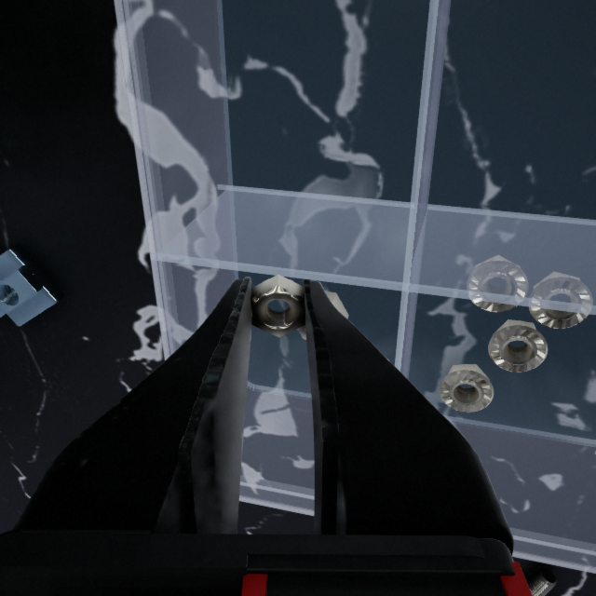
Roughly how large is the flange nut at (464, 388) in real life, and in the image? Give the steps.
True size ≈ 1.3 cm
Edges: (439, 388), (493, 388)
Size in pixels = 493 − 439 = 54 px
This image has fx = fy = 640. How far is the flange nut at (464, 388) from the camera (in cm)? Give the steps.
Distance = focal length × true size / size in pixels = 640 × 1.3 / 54 = 15.4 cm
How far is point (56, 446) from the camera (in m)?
0.225
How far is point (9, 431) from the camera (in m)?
0.228
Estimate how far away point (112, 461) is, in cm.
8.7
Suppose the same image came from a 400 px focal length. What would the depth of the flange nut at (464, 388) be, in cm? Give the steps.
Distance = focal length × true size / size in pixels = 400 × 1.3 / 54 = 9.6 cm
